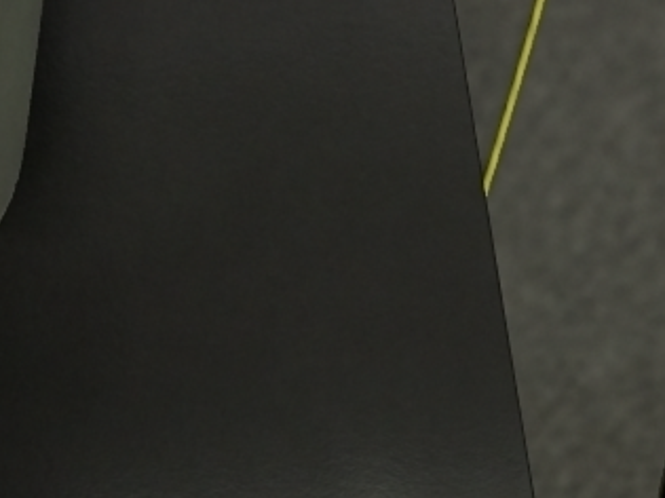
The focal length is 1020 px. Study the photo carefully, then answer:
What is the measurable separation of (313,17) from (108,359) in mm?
131

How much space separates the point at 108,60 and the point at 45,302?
0.083 meters

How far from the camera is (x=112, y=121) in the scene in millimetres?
304

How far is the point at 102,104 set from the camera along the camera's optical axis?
0.302 meters

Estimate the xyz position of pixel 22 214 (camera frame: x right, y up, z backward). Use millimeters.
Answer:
(-97, 11, -315)

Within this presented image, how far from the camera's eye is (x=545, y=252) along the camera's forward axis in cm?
120.3

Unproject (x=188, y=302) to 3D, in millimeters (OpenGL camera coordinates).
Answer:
(-47, -17, -329)

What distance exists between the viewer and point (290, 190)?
314 mm

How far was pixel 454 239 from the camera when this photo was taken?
0.322m

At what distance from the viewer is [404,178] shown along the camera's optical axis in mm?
314

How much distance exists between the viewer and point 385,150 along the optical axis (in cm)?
31.0

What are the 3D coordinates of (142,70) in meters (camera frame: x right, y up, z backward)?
(-0.056, 0.053, -0.298)

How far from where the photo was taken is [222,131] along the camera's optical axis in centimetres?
30.6

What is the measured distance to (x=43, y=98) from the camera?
0.987ft
